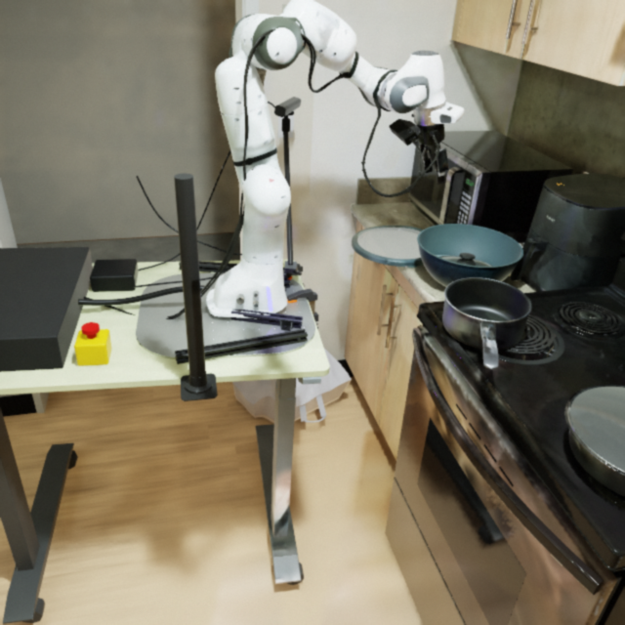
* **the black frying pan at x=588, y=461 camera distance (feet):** 3.2
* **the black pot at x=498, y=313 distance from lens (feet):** 4.7
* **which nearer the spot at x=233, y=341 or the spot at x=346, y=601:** spot at x=233, y=341
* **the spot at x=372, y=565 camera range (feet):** 6.1
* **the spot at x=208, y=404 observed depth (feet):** 8.2
